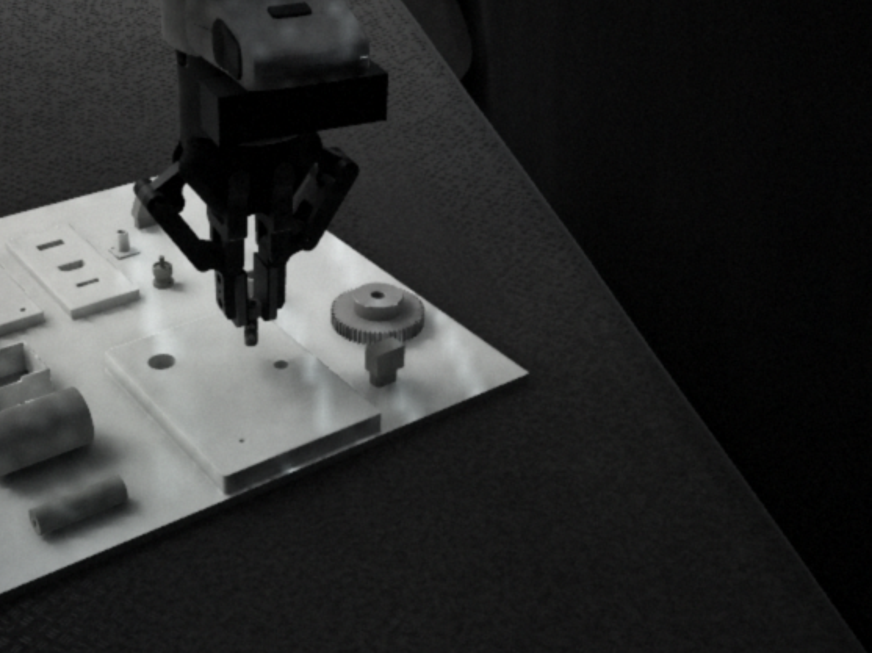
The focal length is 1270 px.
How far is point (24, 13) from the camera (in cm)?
138.0
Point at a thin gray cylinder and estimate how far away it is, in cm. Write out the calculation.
Pixel: (68, 509)
Edges: (31, 524), (125, 485)
Size in the image = √((125 − 31)² + (524 − 485)²) = 102 px
True size ≈ 5.2 cm
Depth = focal length × true size / size in the image = 1270 × 5.2 / 102 = 64.7 cm
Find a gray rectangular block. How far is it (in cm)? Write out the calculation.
Pixel: (385, 370)
Edges: (385, 340), (385, 386)
Size in the image = 386 − 340 = 46 px
True size ≈ 2.9 cm
Depth = focal length × true size / size in the image = 1270 × 2.9 / 46 = 80.1 cm
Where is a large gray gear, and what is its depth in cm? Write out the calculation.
Pixel: (396, 309)
Edges: (330, 317), (423, 309)
Size in the image = √((423 − 330)² + (317 − 309)²) = 93 px
True size ≈ 6.2 cm
Depth = focal length × true size / size in the image = 1270 × 6.2 / 93 = 84.7 cm
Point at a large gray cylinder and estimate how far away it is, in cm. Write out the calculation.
Pixel: (21, 443)
Edges: (23, 402), (44, 460)
Size in the image = √((44 − 23)² + (460 − 402)²) = 62 px
True size ≈ 3.4 cm
Depth = focal length × true size / size in the image = 1270 × 3.4 / 62 = 69.6 cm
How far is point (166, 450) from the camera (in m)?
0.725
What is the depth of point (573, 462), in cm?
72.9
